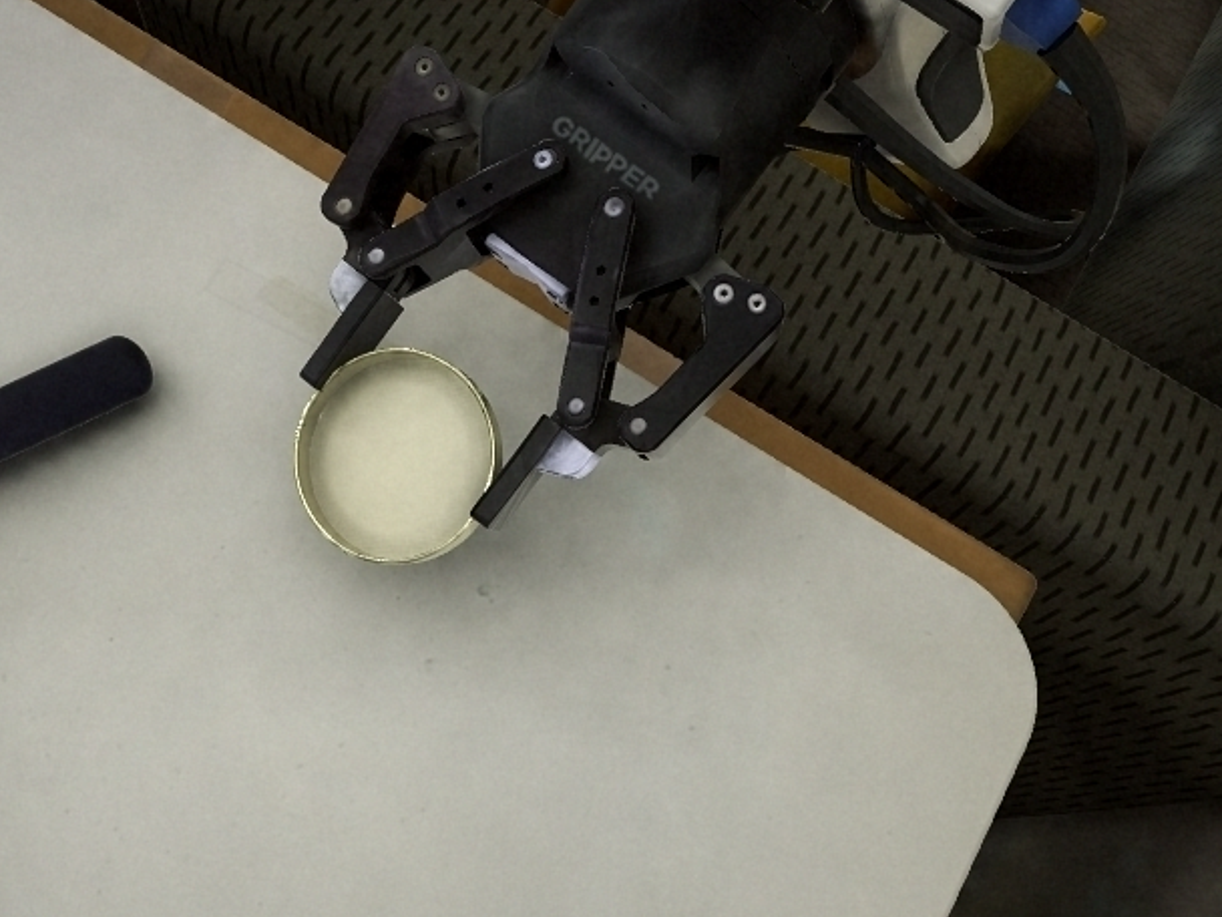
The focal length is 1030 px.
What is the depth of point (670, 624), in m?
0.375
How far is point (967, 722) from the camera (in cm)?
37.5
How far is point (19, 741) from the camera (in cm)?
34.1
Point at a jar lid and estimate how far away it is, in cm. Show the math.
Position in the image: (368, 437)
Edges: (355, 557), (436, 356)
Size in pixels = sqrt((436 - 355)**2 + (557 - 356)**2) = 217 px
True size ~ 6.8 cm
Distance = focal length * true size / size in pixels = 1030 * 6.8 / 217 = 32.3 cm
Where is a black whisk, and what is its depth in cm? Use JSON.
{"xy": [79, 375], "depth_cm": 35.6}
